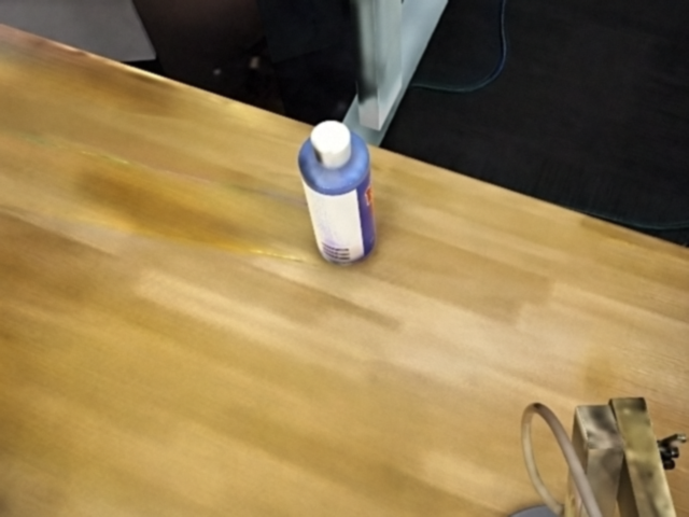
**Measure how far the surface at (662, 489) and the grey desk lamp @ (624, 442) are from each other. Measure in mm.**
26mm

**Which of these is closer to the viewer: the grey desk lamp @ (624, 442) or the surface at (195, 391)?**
the grey desk lamp @ (624, 442)

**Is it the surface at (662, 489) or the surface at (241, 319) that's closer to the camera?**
the surface at (662, 489)

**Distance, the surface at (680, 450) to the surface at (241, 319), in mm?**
363mm

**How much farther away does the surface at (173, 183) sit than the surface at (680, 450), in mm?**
133mm

